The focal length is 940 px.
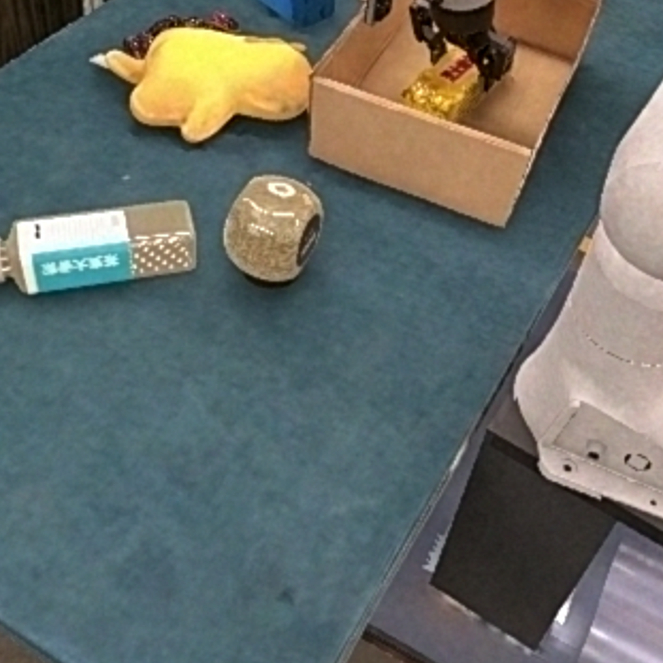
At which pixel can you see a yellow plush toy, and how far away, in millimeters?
[178,58], 1046 millimeters

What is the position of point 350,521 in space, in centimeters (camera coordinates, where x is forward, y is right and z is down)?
(81.8, 1.7, 15.7)

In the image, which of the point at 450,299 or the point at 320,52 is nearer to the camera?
the point at 450,299

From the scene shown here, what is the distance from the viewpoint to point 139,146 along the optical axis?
1.077 m

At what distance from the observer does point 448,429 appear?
0.880 meters

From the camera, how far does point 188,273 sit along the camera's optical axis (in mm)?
967

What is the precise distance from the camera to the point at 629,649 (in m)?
1.130

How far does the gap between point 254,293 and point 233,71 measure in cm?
27.8

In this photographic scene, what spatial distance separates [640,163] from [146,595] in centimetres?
49.6

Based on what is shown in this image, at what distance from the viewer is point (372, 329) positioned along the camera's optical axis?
0.943 meters

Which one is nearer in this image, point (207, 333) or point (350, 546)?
point (350, 546)

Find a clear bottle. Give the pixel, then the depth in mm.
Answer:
(65, 244), 905 mm

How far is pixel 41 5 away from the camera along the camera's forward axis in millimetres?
1648

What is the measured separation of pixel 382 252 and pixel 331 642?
0.411 metres

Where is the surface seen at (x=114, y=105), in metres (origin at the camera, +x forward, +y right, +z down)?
(1.116, -0.258, -0.270)

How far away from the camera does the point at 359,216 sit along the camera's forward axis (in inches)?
40.87

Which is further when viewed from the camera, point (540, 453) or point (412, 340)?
point (412, 340)

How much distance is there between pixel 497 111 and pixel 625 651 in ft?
2.176

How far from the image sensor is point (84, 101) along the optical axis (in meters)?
1.116
